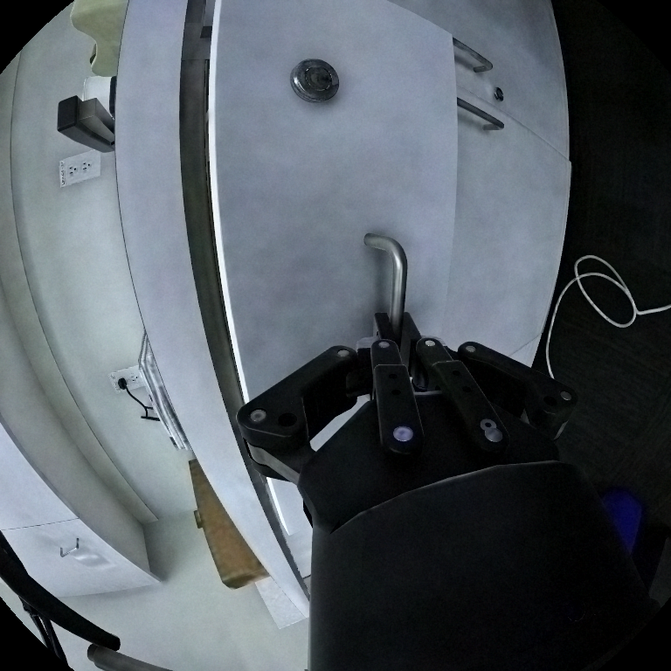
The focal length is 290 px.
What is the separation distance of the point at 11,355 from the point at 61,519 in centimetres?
43.8

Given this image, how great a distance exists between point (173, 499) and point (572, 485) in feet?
4.317

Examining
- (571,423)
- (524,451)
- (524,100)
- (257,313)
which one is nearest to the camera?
(524,451)

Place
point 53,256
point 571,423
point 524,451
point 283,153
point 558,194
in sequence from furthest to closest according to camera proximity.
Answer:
point 571,423
point 53,256
point 558,194
point 283,153
point 524,451

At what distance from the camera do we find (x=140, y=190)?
12.1 centimetres

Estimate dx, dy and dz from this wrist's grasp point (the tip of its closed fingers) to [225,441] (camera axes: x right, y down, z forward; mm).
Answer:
(-122, 92, 45)

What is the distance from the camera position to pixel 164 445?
33.14 inches

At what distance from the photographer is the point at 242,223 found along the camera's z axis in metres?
0.117

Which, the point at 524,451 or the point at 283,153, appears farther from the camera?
the point at 283,153

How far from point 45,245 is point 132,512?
1035mm

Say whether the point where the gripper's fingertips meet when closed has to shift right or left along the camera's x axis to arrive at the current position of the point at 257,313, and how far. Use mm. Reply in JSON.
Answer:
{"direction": "left", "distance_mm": 70}

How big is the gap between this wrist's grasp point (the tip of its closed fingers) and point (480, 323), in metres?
0.292

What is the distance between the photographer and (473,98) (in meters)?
0.229

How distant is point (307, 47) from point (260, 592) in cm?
121.5

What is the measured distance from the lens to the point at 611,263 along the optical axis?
466 mm

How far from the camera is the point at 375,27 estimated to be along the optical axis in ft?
0.317

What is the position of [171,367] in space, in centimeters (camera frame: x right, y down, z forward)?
(-10.8, 2.1, 17.1)

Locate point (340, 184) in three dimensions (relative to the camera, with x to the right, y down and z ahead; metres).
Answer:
(0.002, -0.075, 0.133)

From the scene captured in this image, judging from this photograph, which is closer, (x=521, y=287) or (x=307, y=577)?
(x=521, y=287)

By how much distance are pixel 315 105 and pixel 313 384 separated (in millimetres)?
126

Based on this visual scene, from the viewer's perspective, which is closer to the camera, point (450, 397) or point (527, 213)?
point (450, 397)

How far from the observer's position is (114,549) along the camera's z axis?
0.521 m

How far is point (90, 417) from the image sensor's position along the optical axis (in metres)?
0.662

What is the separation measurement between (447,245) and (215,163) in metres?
0.158

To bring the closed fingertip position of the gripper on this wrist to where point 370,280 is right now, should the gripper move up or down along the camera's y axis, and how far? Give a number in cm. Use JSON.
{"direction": "up", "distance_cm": 2.6}

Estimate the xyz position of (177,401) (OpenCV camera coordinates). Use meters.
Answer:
(-0.111, 0.046, 0.182)

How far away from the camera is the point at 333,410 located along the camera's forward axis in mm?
124
